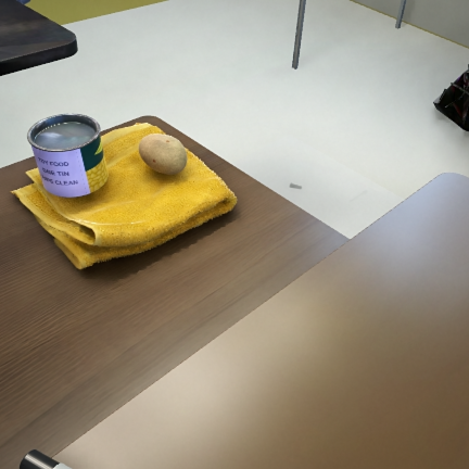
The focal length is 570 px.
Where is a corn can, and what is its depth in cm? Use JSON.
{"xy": [53, 137], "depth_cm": 55.3}
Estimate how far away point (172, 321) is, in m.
0.48
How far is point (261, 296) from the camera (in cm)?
51.3
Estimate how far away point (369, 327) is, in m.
0.33
